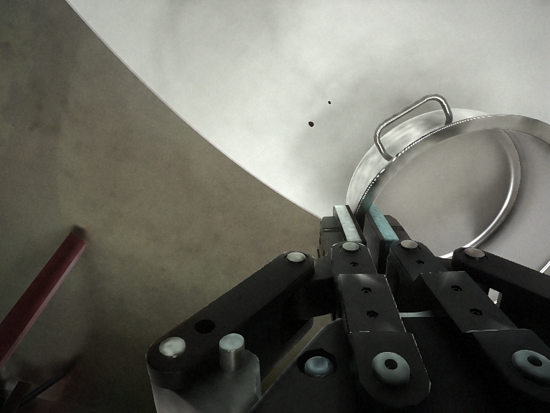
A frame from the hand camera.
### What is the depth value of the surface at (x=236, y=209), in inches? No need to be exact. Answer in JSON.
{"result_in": 41}

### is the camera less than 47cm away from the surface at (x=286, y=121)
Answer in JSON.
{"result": true}

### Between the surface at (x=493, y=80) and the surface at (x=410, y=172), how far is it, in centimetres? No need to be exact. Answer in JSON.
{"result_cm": 7}

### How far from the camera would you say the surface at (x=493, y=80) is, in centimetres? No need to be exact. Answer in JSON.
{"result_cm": 20}

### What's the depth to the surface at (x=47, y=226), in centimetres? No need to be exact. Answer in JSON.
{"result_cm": 103}

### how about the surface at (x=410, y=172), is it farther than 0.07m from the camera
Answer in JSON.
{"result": true}

